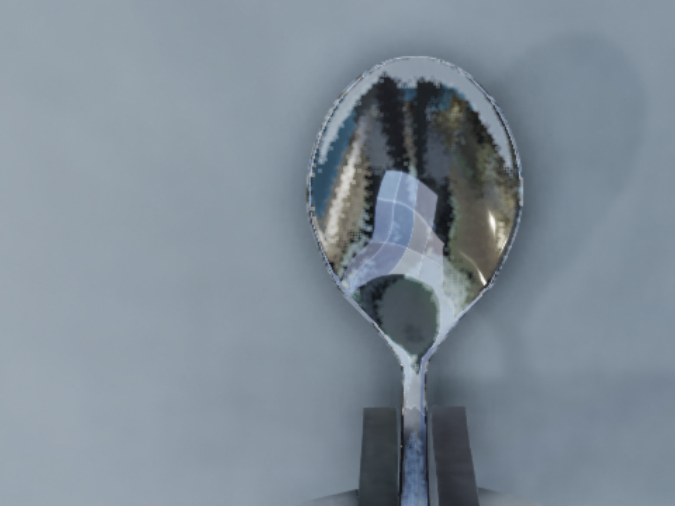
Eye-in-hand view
- Determine the distance from pixel (66,167) to the silver spoon located at (404,189). Reply in plain English.
- The distance of pixel (66,167) from the silver spoon located at (404,189) is about 65 millimeters.
- Estimate depth: pixel (66,167). Reply in plain English.
- The camera sees pixel (66,167) at a depth of 193 millimeters.
- Pixel (557,311) — depth? Reply in plain English.
- The camera sees pixel (557,311) at a depth of 197 millimeters.
- Tell me the distance from the viewpoint to pixel (221,52). Reply in plain English.
- The camera sees pixel (221,52) at a depth of 183 millimeters.
- I want to know how far pixel (62,481) is from pixel (284,259). Reply in plain English.
- Pixel (284,259) lies at a distance from pixel (62,481) of about 70 millimeters.
- distance from camera to the silver spoon located at (404,189)? Reply in plain English.
- The estimated depth of the silver spoon located at (404,189) from the camera is 174 millimeters.
- What depth would a depth sensor at the camera report for pixel (62,481)? Reply in plain English.
- In this image, the depth of pixel (62,481) is roughly 218 millimeters.
- Check whether the distance from the camera to pixel (113,463) is below 430 millimeters. Reply YES or NO.
- YES
